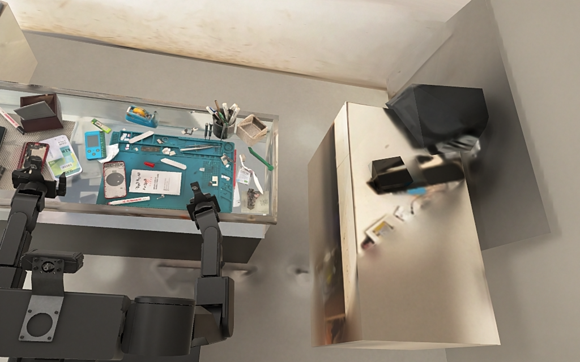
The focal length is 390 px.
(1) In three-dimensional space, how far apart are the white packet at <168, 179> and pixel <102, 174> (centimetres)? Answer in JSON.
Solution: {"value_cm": 23}
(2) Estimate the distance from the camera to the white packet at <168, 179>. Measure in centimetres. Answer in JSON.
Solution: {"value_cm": 144}
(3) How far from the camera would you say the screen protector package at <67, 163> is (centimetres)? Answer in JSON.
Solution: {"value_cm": 137}
